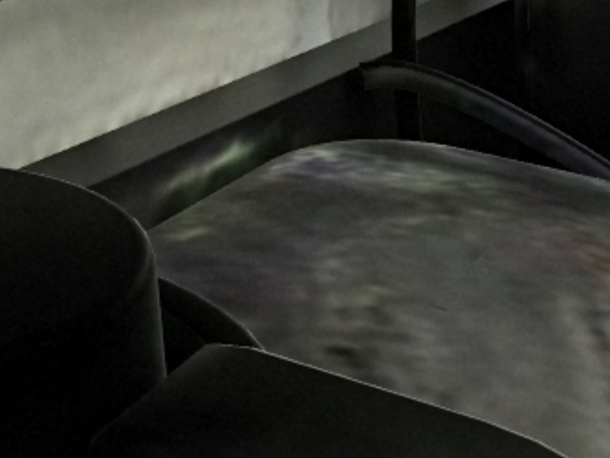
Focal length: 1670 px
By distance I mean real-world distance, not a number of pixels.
line length the spot at x=217, y=286 to the spot at x=147, y=400:
204 mm
closer to camera (the spot at x=499, y=46 vs the spot at x=147, y=400):
the spot at x=147, y=400
the spot at x=383, y=294 z distance from camera:
365 mm
sensor-to-spot at x=295, y=55 distance:
539 mm
spatial distance the spot at x=383, y=294 to the spot at x=295, y=55:
189 mm
the spot at x=217, y=286-to-spot at x=187, y=119 depth gap:
104 mm
